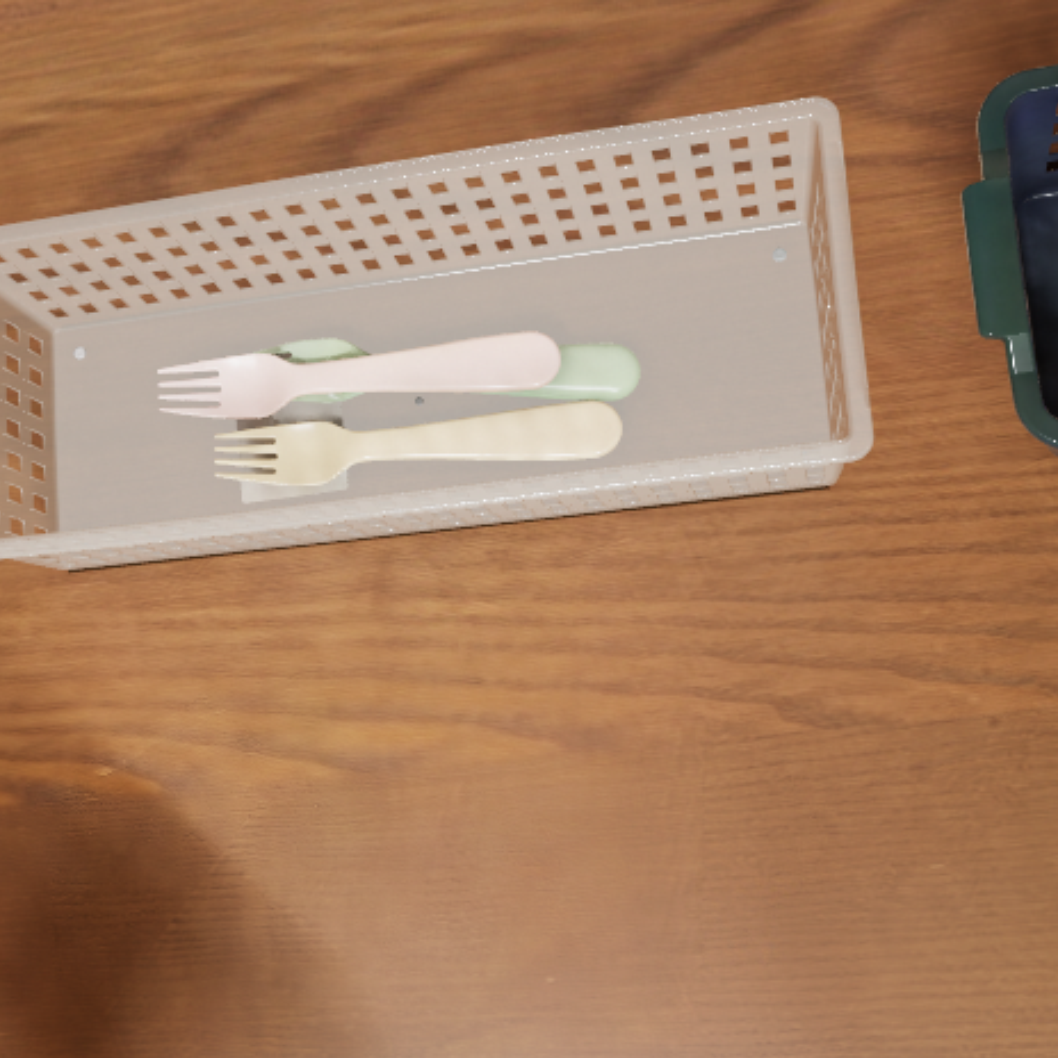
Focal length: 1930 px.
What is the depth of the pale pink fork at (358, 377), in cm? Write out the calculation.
Actual span ≈ 13.7 cm
Edge pixels: (221, 388), (560, 361)
Span in pixels = √((560 - 221)² + (388 - 361)²) = 340 px
Depth = focal length · actual span / span in pixels = 1930 · 13.7 / 340 = 77.8 cm
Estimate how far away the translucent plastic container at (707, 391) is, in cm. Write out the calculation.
Actual span ≈ 14.0 cm
Edge pixels: (367, 164), (409, 535)
Span in pixels = √((409 - 367)² + (535 - 164)²) = 373 px
Depth = focal length · actual span / span in pixels = 1930 · 14.0 / 373 = 72.4 cm
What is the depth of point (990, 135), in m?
0.636
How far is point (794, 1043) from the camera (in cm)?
68.6
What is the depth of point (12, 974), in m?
0.769
